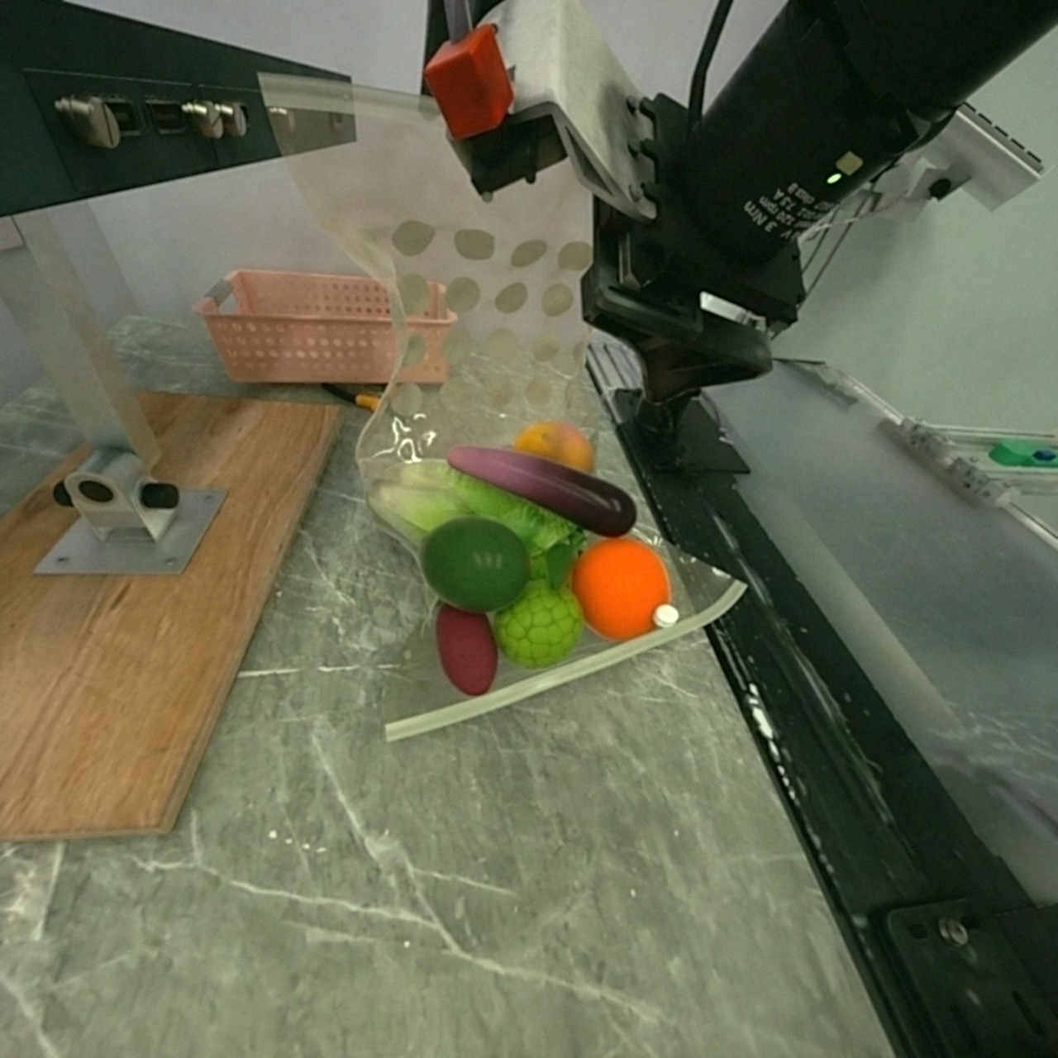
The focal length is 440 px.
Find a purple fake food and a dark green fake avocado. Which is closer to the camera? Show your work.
Purple fake food: at (606, 498), depth ~ 32.9 cm
Dark green fake avocado: at (490, 565), depth ~ 27.8 cm
Compare the depths: 27.8 < 32.9
Closer to the camera: dark green fake avocado
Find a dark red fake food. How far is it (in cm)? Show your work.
Position in the image: (459, 650)
Edges: (437, 649), (498, 649)
Size in pixels = 498 - 437 = 61 px
True size ~ 4.2 cm
Depth = focal length * true size / size in pixels = 440 * 4.2 / 61 = 30.3 cm
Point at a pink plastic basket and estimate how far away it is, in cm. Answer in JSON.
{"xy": [364, 350], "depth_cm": 55.0}
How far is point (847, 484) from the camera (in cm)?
59.5
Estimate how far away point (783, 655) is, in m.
0.382
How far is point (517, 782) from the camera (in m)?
0.286
